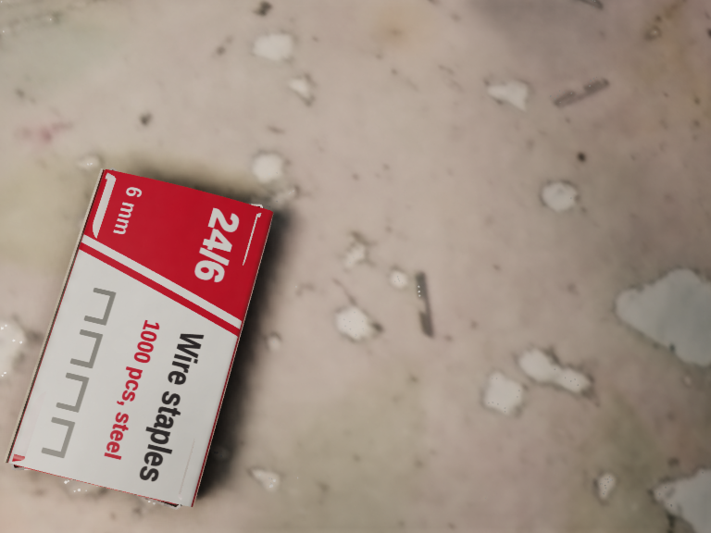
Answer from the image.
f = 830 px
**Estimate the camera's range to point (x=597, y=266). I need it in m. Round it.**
0.16 m

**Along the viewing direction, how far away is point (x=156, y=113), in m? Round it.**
0.16 m

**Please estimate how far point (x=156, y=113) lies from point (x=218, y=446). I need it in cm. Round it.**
6 cm

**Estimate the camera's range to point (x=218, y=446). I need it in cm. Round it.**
15 cm

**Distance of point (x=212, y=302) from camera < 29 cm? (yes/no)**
yes

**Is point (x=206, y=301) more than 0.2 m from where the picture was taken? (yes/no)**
no

